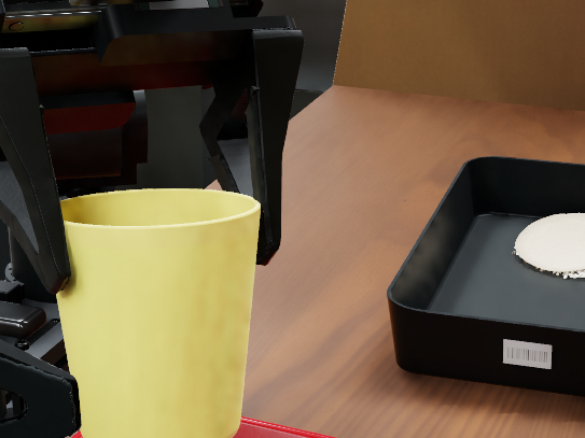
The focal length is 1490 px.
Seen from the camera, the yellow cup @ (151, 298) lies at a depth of 19.3 inches.
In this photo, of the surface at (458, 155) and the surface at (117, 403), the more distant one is the surface at (458, 155).
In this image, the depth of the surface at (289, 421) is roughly 31.1 inches.
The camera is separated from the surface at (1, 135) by 19.3 inches.
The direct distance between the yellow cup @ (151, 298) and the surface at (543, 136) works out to 31.1 inches.
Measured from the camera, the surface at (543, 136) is 48.5 inches away.
